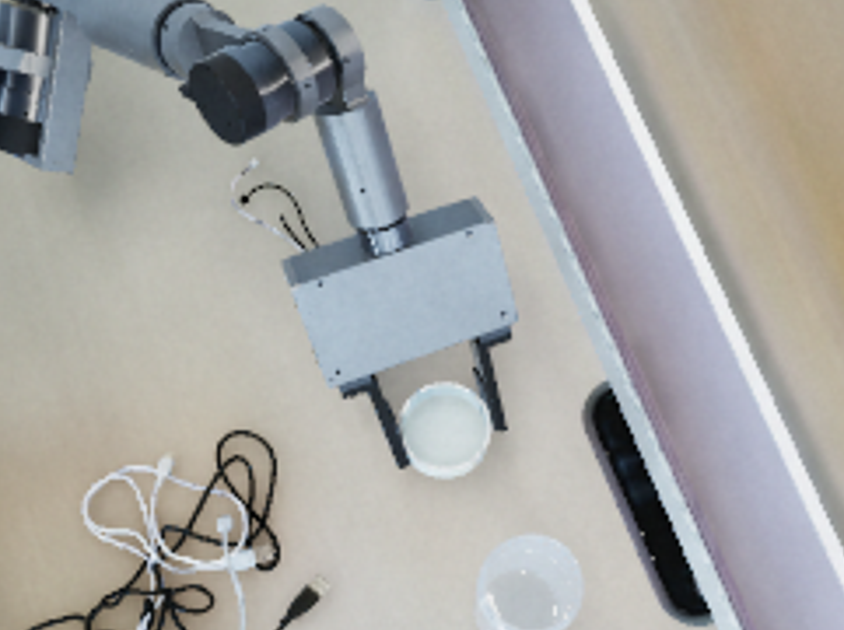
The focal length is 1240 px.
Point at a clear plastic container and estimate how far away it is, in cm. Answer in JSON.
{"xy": [509, 614], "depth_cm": 86.4}
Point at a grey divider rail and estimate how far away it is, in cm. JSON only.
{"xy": [565, 239], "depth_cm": 91.7}
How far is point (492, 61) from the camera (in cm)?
92.5
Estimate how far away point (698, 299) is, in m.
0.720
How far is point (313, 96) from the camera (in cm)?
72.6
